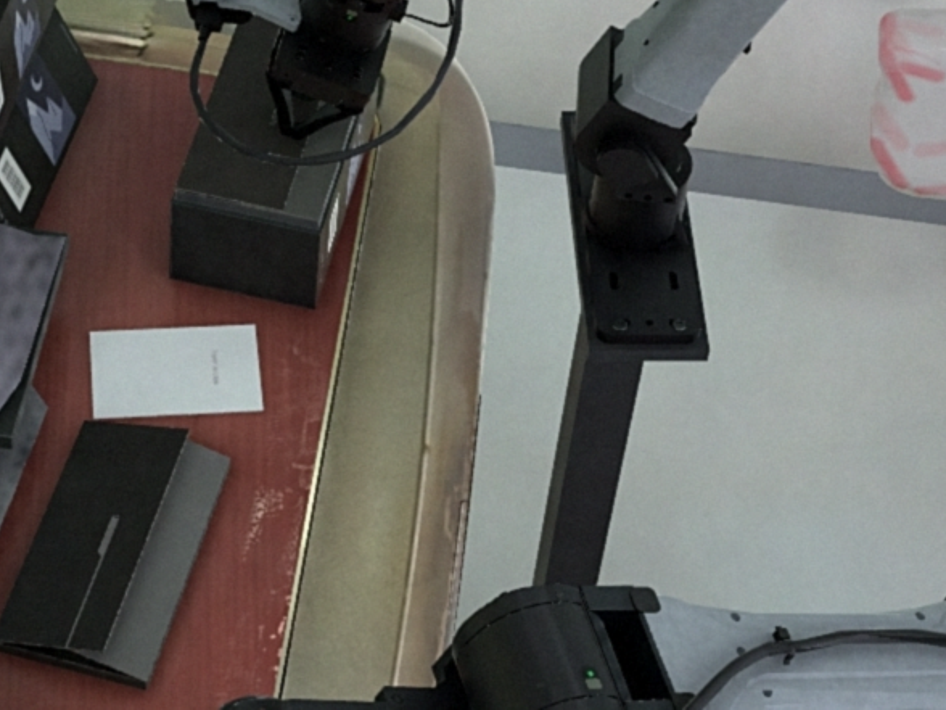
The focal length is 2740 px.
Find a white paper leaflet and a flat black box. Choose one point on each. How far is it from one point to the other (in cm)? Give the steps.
White paper leaflet: pixel (185, 369), depth ≈ 177.3 cm
Flat black box: pixel (87, 619), depth ≈ 160.9 cm
Difference in the image plane ≈ 13.7 cm
Depth difference = 177.3 − 160.9 = 16.4 cm
Total distance = √(difference in the image plane² + depth difference²) = √(13.7² + 16.4²) = 21.4 cm
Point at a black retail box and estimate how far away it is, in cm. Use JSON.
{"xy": [209, 263], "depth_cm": 180.7}
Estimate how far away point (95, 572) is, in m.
1.63
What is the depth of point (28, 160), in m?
1.85
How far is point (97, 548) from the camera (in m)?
1.65
